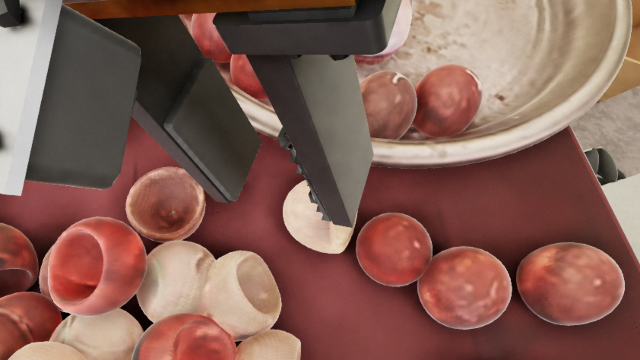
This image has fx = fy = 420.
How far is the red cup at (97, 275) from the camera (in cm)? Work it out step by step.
Physical span: about 3.2 cm
Endpoints: (97, 216), (97, 315)
Span in the image = 315 - 216 = 99 px
Depth = focal length * physical span / span in the image = 420 * 3.2 / 99 = 13.6 cm
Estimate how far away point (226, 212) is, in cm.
18.6
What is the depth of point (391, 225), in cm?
16.4
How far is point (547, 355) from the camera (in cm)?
16.4
